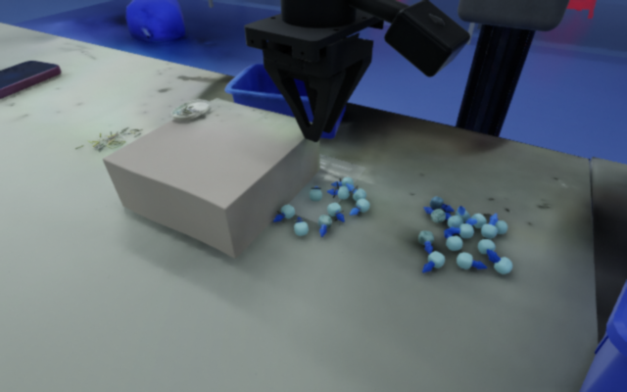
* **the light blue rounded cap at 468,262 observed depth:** 301 millimetres.
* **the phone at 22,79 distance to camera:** 597 millimetres.
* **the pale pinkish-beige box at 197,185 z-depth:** 303 millimetres.
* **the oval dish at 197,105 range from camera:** 413 millimetres.
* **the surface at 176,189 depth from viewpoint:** 303 millimetres.
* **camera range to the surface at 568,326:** 266 millimetres.
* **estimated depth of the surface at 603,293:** 287 millimetres.
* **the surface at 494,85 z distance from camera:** 827 millimetres.
